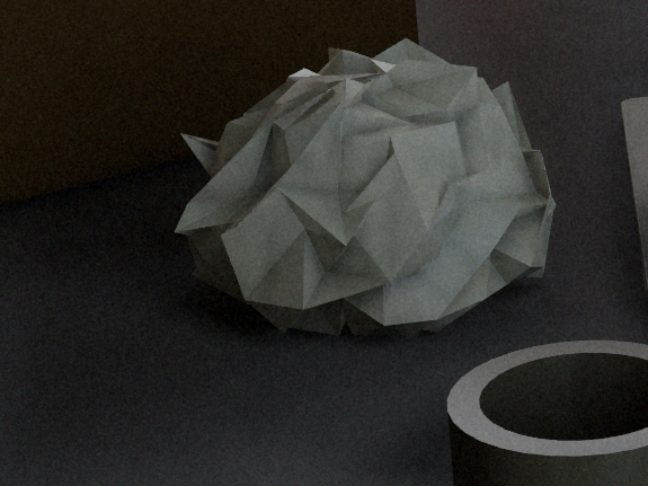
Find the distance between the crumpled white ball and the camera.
93.7 centimetres
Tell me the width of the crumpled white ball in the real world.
16.7 centimetres
